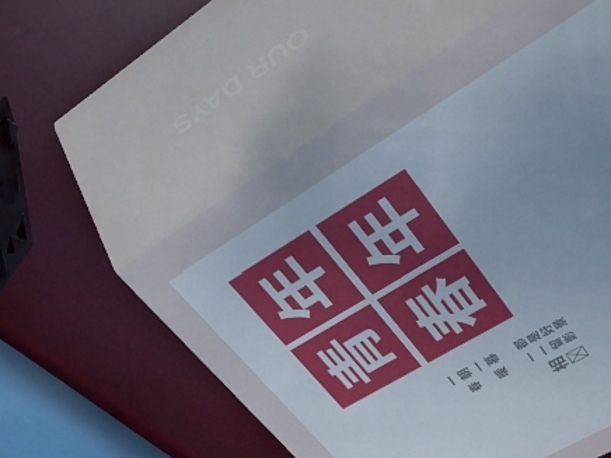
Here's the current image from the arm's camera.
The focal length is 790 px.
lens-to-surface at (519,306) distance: 21 cm
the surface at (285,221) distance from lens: 20 cm
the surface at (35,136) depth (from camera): 23 cm
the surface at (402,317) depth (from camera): 22 cm
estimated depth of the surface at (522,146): 19 cm
